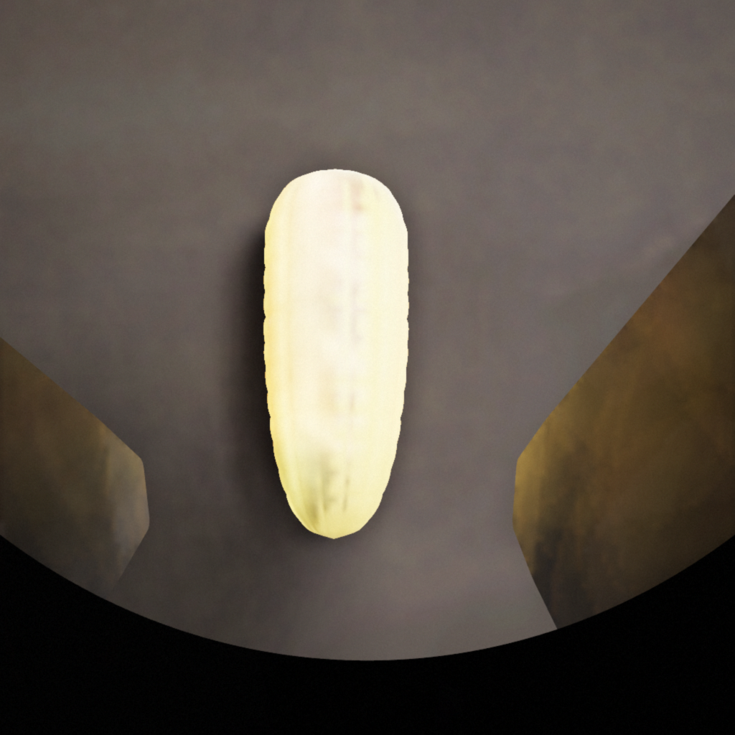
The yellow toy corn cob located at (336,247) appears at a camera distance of 142mm.
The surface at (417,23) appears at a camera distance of 185mm.
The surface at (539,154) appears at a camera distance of 180mm.
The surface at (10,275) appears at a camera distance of 177mm.
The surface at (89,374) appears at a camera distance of 174mm.
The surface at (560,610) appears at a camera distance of 81mm.
